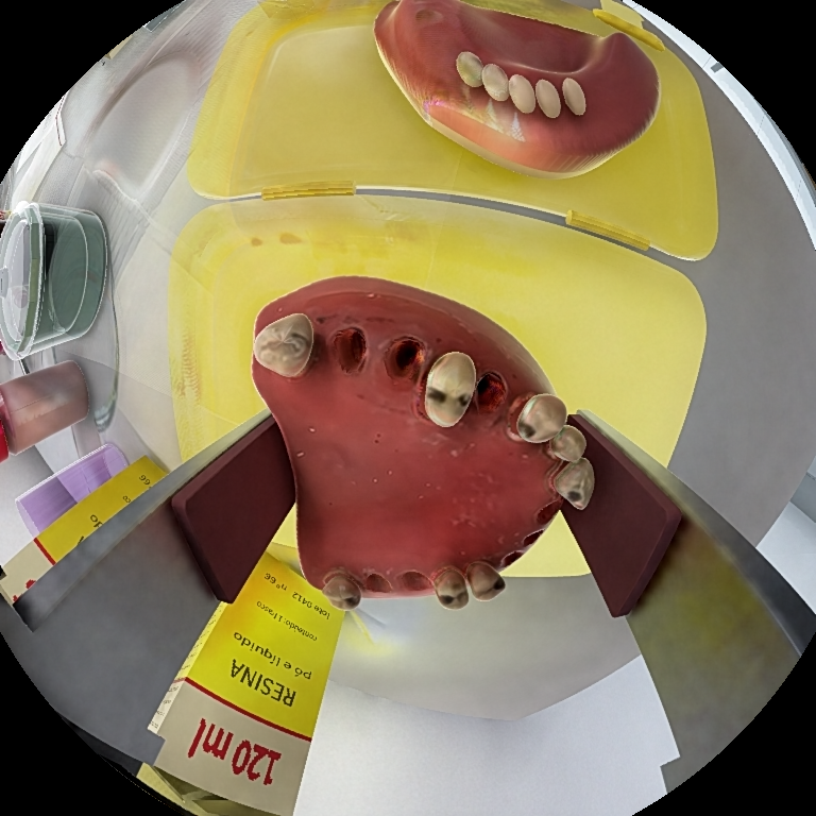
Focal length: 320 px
### What is the remaining forward travel for the fingers to reach the greenish transparent jar at column 86, row 242 in metres?
Roughly 0.014 m

### In the wrist camera image, does the gripper need to move up or down to point straight at the greenish transparent jar at column 86, row 242?
Up

### Is the greenish transparent jar at column 86, row 242 on the gripper's right or left side?
Left

